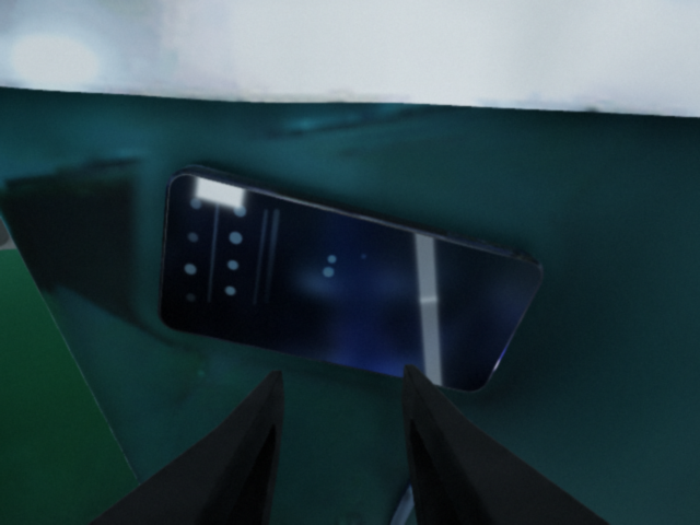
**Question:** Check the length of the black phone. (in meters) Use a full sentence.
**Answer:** Judging from the image, the black phone is about 0.162 m long.

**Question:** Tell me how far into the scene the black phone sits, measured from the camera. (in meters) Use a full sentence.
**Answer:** Measured from the camera, the black phone is 0.164 m away.

